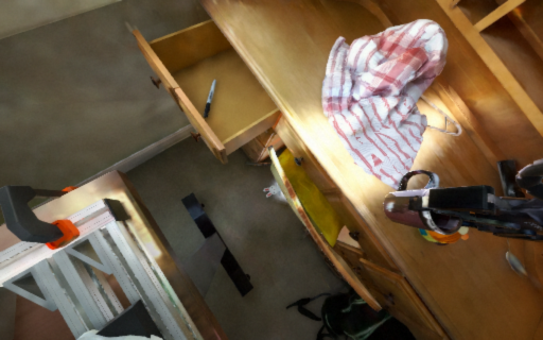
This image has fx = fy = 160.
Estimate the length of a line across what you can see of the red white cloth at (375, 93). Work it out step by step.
Real size ≈ 22.1 cm
Endpoints: (324, 79), (416, 105)
Size in the image = √((416 − 324)² + (105 − 79)²) = 96 px
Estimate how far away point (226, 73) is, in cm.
55.3
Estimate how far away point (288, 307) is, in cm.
96.9
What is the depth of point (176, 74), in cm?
51.6
